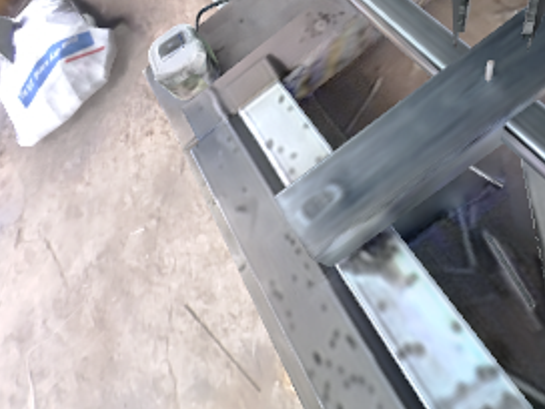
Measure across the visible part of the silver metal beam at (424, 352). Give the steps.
True span ≈ 3.9 cm
Endpoints: (400, 368), (467, 325)
Span in the image = √((467 - 400)² + (368 - 325)²) = 80 px
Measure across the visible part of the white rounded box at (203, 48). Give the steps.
True span ≈ 5.1 cm
Endpoints: (187, 24), (218, 71)
Span in the image = √((218 - 187)² + (71 - 24)²) = 56 px
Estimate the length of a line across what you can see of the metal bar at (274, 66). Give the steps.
True span ≈ 5.5 cm
Endpoints: (258, 46), (301, 100)
Span in the image = √((301 - 258)² + (100 - 46)²) = 69 px
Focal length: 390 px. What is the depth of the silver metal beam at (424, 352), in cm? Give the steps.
Distance = focal length · true span / span in the image = 390 · 3.9 / 80 = 19.0 cm
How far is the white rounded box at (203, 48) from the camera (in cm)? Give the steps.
Distance = focal length · true span / span in the image = 390 · 5.1 / 56 = 35.5 cm
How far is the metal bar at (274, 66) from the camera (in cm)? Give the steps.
Distance = focal length · true span / span in the image = 390 · 5.5 / 69 = 31.1 cm
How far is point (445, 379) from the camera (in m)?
0.183
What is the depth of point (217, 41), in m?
0.387
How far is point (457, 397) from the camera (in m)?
0.179
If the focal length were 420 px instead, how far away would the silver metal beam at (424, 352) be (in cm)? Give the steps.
Distance = focal length · true span / span in the image = 420 · 3.9 / 80 = 20.5 cm
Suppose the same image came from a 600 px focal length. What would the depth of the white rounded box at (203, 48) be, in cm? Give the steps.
Distance = focal length · true span / span in the image = 600 · 5.1 / 56 = 54.6 cm
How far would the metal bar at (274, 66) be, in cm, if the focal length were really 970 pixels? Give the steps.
Distance = focal length · true span / span in the image = 970 · 5.5 / 69 = 77.3 cm
